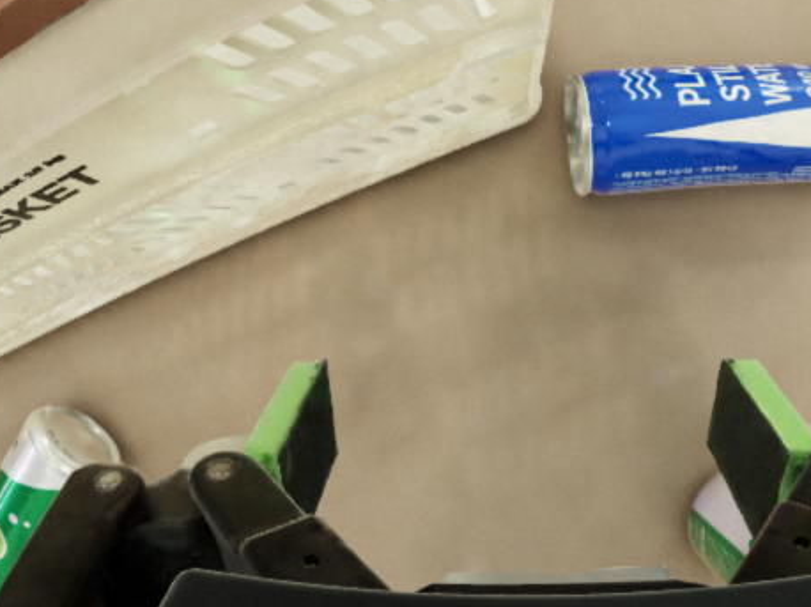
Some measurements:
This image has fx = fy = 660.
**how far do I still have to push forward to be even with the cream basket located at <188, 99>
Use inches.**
Looks like 1.2 inches.

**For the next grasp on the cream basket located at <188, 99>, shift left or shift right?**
Left, that's it.

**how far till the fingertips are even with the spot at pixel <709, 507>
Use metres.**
0.070 metres more.

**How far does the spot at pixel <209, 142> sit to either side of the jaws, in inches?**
About 3.7 inches left, I think.

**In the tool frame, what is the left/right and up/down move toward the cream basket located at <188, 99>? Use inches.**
Move 3.5 inches left and 2.5 inches up.

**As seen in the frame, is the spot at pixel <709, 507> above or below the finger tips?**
In the frame, the spot at pixel <709, 507> is below the finger tips.

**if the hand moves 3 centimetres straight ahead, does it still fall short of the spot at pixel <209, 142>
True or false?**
true

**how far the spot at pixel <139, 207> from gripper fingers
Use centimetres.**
The gap is 14.6 centimetres.

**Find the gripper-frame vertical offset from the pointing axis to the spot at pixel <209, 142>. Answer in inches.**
Go 1.9 inches up.

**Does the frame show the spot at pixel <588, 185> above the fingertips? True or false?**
True.

